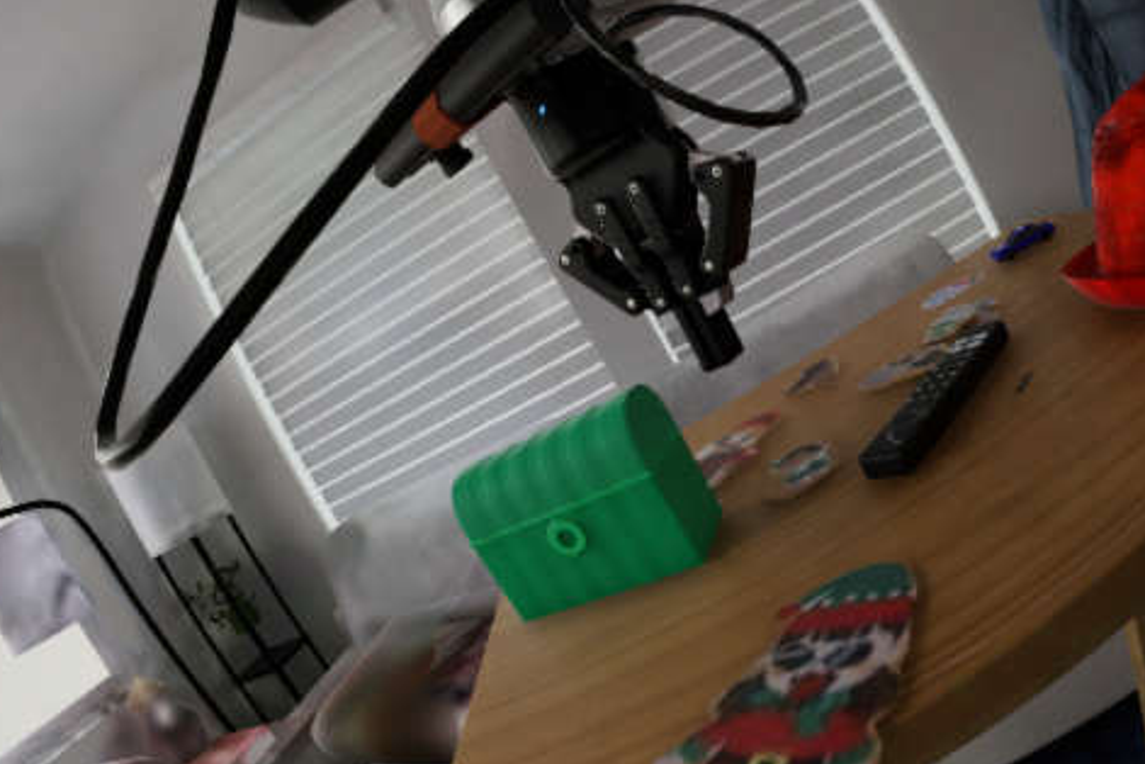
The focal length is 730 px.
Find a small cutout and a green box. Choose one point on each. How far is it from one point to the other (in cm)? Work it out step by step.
Small cutout: pixel (818, 458), depth ≈ 41.7 cm
Green box: pixel (536, 514), depth ≈ 39.6 cm
Difference across the image ≈ 17.0 cm
Depth difference = 41.7 - 39.6 = 2.1 cm
Total distance = √(difference across the image² + depth difference²) = √(17.0² + 2.1²) = 17.1 cm
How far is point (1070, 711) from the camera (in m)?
0.838
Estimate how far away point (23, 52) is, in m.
1.266
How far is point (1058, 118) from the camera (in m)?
1.491
